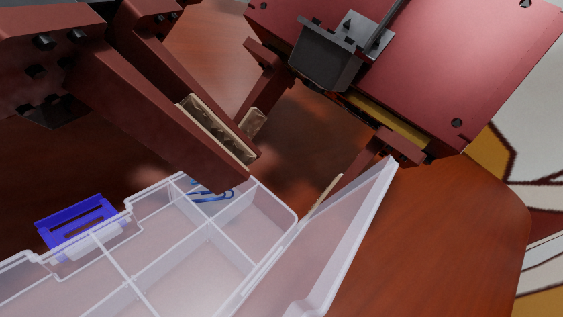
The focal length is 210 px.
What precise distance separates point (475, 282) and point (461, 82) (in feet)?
0.488

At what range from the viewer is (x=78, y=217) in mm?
115

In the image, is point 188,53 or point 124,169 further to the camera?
point 188,53

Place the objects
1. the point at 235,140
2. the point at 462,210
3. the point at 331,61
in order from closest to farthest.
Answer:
the point at 331,61
the point at 235,140
the point at 462,210

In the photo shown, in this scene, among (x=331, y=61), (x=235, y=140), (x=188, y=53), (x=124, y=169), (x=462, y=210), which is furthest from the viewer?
(x=188, y=53)

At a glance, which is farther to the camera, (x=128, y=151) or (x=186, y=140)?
(x=128, y=151)

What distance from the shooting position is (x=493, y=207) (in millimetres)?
208

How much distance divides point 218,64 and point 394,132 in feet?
0.727

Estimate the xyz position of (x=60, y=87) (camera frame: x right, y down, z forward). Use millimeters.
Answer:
(-75, -25, 82)

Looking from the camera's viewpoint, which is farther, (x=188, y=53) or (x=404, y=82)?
(x=188, y=53)

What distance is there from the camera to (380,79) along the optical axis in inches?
3.94

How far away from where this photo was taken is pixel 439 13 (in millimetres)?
93

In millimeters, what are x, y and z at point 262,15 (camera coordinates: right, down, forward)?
(-10, -84, 125)

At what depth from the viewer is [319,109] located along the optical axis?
24.8cm

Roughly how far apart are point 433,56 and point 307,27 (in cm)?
6.2

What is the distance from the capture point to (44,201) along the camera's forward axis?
4.60 inches

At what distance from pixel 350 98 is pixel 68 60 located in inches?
4.17

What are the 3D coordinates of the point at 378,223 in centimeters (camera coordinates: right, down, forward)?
(7.6, 4.9, 15.6)

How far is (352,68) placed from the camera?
0.285ft

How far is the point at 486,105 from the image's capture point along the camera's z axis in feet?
0.274

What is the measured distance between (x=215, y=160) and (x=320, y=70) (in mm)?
56

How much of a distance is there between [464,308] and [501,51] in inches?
6.01

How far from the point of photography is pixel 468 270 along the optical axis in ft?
0.481
